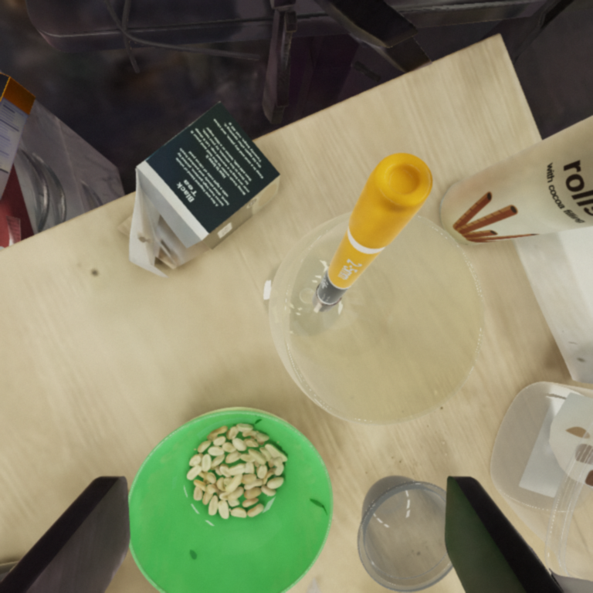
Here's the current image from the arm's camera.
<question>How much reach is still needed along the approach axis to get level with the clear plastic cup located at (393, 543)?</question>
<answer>20.9 centimeters</answer>
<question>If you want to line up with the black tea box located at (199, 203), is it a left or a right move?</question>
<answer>left</answer>
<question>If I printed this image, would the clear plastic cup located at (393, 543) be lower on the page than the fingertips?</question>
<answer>yes</answer>
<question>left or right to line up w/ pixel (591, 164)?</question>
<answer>right</answer>
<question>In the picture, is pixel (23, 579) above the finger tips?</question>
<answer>no</answer>
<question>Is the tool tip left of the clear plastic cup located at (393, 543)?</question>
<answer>yes</answer>
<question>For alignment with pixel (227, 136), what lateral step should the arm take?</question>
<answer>left 4.7 centimeters</answer>
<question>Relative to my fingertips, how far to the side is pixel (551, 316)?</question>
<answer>right 26.3 centimeters</answer>
